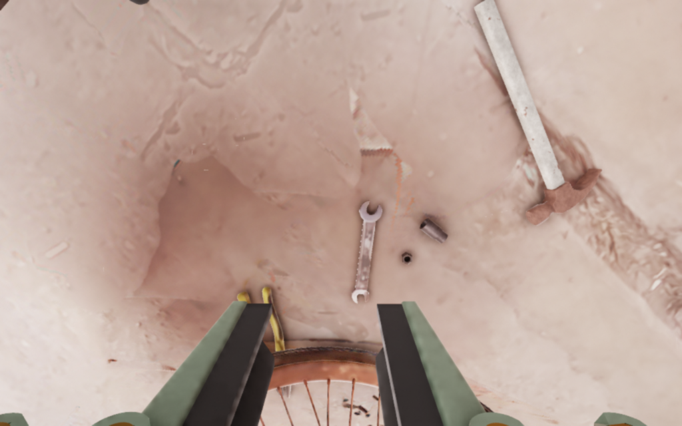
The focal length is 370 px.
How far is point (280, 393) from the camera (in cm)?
52.6
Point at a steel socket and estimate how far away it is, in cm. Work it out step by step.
Location: (433, 231)
Endpoints: (422, 222), (445, 239)
Size in the image = √((445 - 422)² + (239 - 222)²) = 29 px
Real size ≈ 4.1 cm
Distance = focal length × real size / size in the image = 370 × 4.1 / 29 = 52.3 cm
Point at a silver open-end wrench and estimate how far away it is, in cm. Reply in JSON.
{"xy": [363, 261], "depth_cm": 56.7}
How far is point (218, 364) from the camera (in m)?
0.08
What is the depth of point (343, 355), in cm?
57.2
